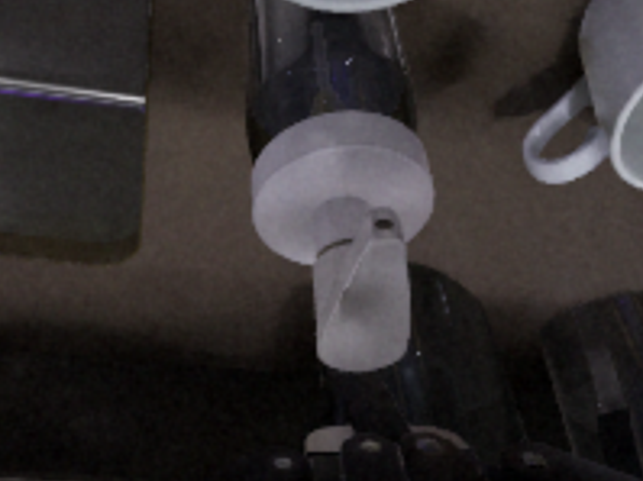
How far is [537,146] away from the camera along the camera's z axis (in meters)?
0.282

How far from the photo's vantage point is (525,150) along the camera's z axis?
276mm

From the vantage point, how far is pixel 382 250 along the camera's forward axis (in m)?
0.132

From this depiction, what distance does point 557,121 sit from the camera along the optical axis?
28.4cm

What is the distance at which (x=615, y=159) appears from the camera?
0.256 m

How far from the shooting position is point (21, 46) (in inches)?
18.19

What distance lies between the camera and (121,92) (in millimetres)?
501

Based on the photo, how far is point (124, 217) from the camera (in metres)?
0.440

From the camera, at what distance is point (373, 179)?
187 mm
